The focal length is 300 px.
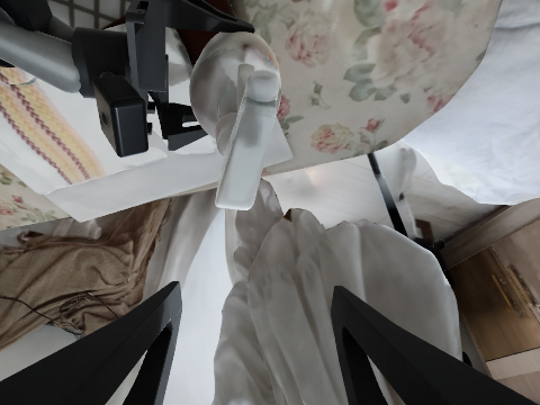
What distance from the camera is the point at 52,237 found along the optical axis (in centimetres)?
89.8

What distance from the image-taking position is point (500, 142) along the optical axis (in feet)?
2.457

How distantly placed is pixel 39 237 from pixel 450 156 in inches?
47.39

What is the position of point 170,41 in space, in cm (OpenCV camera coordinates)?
(-11.4, -18.2, 32.8)

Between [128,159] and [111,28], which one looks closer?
[111,28]

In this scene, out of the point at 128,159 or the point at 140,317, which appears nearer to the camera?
the point at 140,317

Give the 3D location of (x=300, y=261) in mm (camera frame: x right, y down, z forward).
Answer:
(45, 92, 479)

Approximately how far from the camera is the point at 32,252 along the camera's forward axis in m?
0.822

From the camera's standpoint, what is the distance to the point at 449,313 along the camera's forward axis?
1.351 feet

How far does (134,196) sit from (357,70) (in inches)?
16.39

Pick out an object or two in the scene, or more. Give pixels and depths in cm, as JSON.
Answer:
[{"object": "long black bar", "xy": [384, 190], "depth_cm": 64.2}]

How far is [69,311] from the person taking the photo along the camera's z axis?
917mm

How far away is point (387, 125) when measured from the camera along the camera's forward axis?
44.7 cm

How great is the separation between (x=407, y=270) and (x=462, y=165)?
0.515 meters

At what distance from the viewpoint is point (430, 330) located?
15.58 inches

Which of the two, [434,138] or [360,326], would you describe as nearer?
[360,326]

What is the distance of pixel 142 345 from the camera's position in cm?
7.7

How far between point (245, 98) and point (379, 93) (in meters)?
0.318
